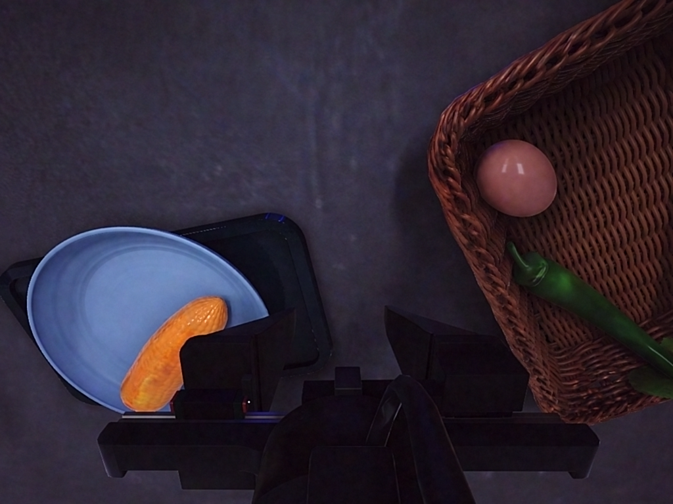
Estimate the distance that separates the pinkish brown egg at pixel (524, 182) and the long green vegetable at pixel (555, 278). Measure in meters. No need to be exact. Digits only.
0.08
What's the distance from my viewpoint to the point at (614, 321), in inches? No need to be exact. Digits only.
10
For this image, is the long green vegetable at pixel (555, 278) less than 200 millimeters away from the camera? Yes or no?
No
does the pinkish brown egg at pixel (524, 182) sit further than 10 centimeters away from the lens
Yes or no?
Yes
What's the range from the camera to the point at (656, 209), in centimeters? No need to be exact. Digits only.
25
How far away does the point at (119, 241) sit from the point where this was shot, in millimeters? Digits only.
257
